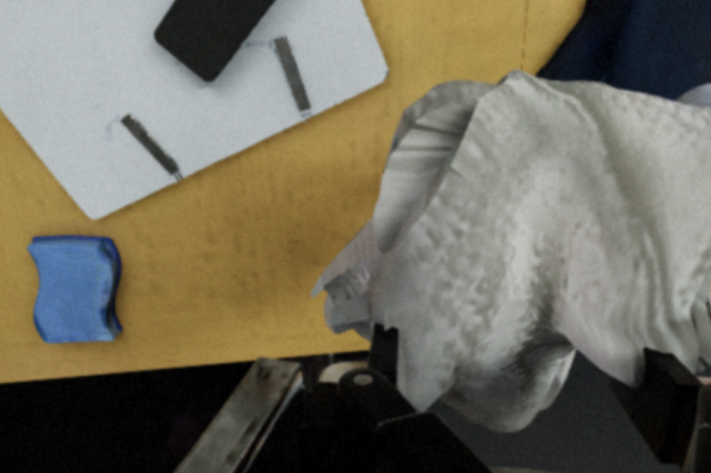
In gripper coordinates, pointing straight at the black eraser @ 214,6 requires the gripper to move up.
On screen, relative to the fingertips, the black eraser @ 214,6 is higher.
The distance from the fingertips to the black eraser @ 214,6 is 33.4 cm.
